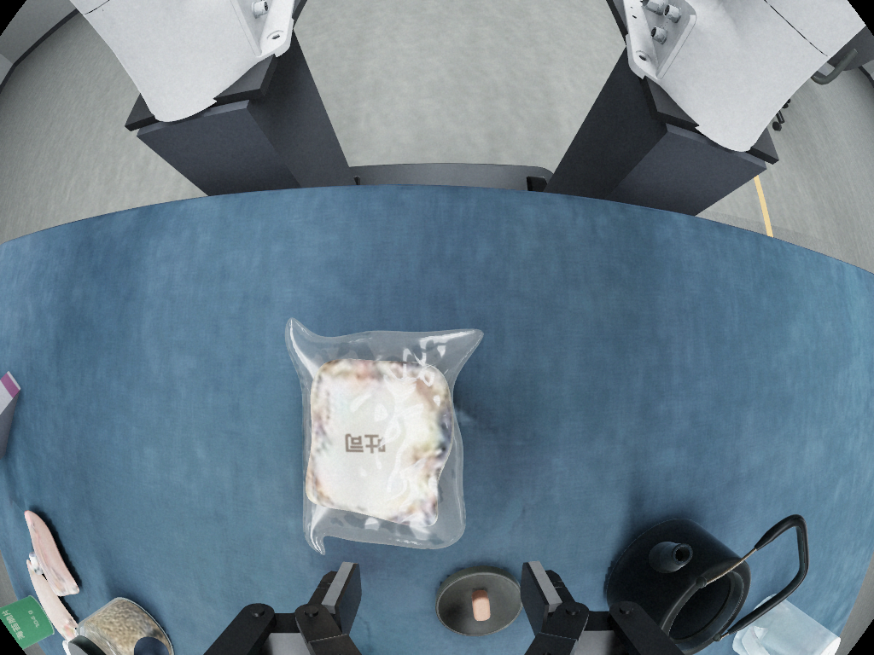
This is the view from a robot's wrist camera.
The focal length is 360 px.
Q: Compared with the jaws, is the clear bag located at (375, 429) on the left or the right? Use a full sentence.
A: In the photo, the clear bag located at (375, 429) is found to the left of the gripper.
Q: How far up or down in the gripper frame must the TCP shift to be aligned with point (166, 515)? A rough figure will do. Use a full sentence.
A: The up/down move of the end effector in its own frame that lines it up with point (166, 515) is 1 inch down.
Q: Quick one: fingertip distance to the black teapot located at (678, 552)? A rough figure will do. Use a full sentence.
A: The Euclidean distance from the gripper fingertips to the black teapot located at (678, 552) is 5 inches.
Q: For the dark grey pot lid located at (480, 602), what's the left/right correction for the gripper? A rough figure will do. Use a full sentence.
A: Lining my fingers up with the dark grey pot lid located at (480, 602) takes a sideways move of 1 inch to the right.
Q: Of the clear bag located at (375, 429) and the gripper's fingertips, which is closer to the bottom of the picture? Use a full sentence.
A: The gripper's fingertips are closer to the bottom edge than the clear bag located at (375, 429).
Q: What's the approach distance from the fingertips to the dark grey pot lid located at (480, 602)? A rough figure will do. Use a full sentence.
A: The fingertips would draw level with the dark grey pot lid located at (480, 602) after a forward move of 2 inches.
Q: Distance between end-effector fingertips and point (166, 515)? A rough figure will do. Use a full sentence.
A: From the end effector fingertips to point (166, 515) it is 9 inches.
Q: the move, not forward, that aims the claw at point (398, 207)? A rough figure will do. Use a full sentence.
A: The lateral and vertical move bringing the gripper in line with point (398, 207) is 1 inch to the left and 8 inches up.
